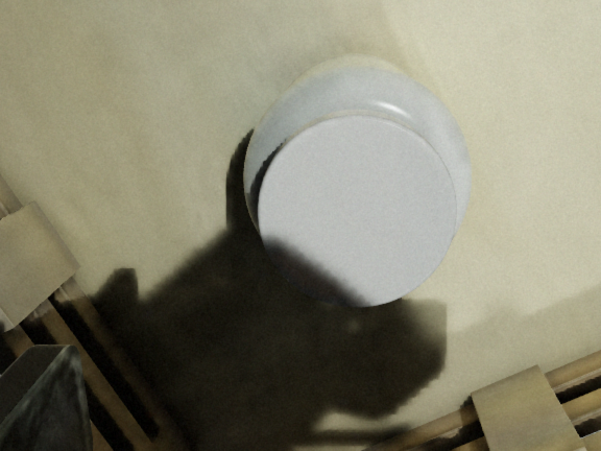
> Quick check: width of the bottle cap at x=365, y=224?
40 mm wide.
